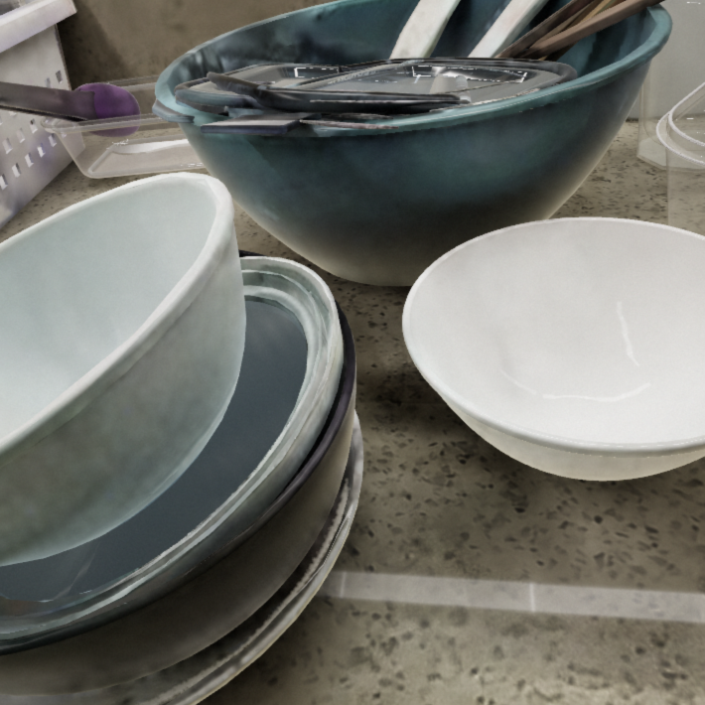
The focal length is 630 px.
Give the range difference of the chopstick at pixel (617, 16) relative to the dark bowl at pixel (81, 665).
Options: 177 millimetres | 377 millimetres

177 millimetres

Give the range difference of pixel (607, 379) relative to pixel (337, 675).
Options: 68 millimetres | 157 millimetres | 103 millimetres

68 millimetres

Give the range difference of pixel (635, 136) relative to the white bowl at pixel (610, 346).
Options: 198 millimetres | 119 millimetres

198 millimetres

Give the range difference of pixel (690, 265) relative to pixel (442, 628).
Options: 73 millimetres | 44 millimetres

44 millimetres

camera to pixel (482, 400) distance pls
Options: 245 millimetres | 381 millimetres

245 millimetres

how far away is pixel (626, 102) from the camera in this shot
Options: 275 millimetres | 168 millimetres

275 millimetres

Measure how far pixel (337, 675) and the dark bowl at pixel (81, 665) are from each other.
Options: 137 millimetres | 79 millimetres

79 millimetres

